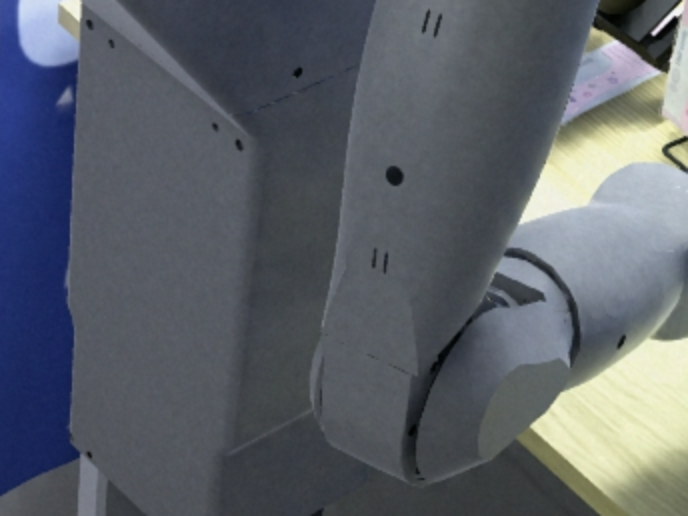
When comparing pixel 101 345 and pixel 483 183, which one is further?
pixel 101 345

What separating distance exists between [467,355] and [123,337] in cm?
42.6

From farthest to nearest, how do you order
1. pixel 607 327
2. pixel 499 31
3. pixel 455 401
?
pixel 607 327
pixel 455 401
pixel 499 31

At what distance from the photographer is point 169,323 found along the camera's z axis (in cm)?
180.5

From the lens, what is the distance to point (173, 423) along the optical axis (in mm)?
1851

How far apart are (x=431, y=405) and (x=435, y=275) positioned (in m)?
0.085

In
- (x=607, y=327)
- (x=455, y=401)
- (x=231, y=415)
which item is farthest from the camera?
(x=231, y=415)

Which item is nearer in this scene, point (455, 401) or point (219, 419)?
point (455, 401)

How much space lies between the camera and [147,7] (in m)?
1.500

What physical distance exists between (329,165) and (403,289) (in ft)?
0.888

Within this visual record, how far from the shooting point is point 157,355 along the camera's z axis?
1.833m

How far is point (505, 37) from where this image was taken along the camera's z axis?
1.386 metres

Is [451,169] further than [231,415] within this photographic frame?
No

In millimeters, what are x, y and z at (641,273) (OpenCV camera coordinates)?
(183, 9, 1681)

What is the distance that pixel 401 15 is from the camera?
4.609ft

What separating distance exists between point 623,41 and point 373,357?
89.4 cm

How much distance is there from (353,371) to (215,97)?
0.203m

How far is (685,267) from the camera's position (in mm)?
1746

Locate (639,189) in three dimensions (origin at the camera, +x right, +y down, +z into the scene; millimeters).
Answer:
(193, -45, 1782)

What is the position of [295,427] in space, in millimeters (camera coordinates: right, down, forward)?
(-34, 116, 1867)

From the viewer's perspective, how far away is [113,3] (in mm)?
1521

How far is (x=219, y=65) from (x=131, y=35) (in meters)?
0.097

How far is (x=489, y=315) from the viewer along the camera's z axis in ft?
4.958
